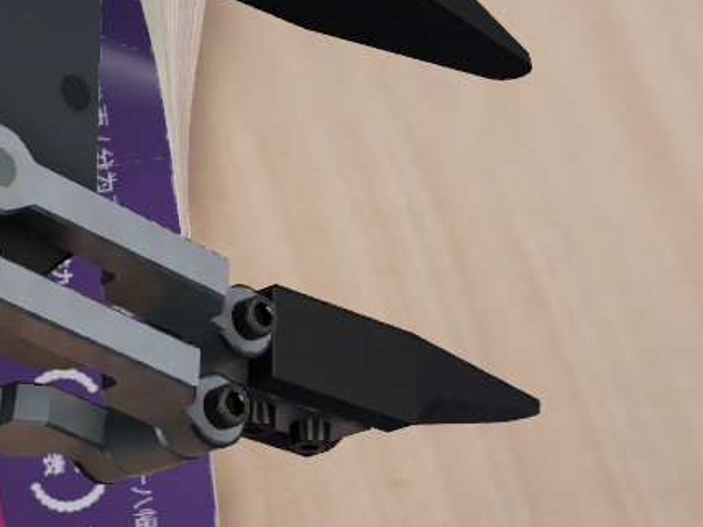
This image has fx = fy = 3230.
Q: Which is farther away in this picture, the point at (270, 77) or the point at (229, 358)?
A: the point at (270, 77)
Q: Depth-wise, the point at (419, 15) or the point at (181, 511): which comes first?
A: the point at (419, 15)
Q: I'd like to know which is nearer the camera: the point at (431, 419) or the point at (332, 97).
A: the point at (431, 419)
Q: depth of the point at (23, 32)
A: ~15.1 inches
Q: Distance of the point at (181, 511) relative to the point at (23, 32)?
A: ~9.9 inches
